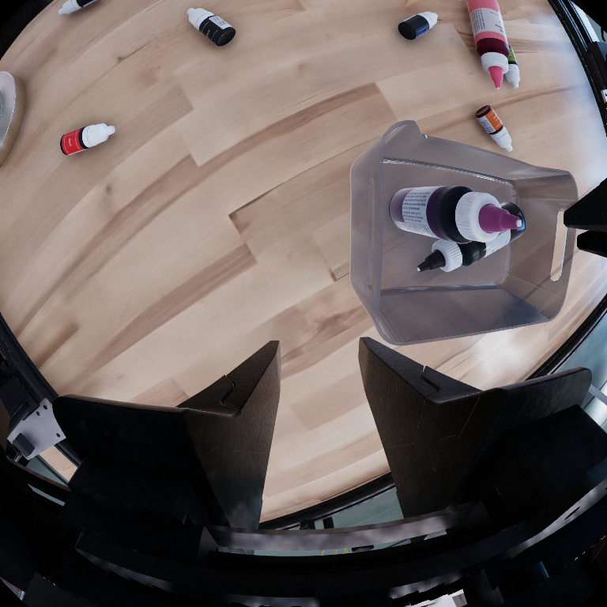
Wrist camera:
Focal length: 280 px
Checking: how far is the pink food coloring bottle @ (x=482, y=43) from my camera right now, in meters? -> Approximately 0.144 m.
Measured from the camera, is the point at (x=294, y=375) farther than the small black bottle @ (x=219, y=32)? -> Yes
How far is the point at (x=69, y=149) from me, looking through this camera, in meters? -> It's about 0.144 m away.
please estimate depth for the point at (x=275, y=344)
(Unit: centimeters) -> About 9.9 cm.
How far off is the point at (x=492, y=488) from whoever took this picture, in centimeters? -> Roughly 3.4 cm from the viewpoint.
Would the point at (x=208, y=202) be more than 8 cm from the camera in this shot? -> Yes
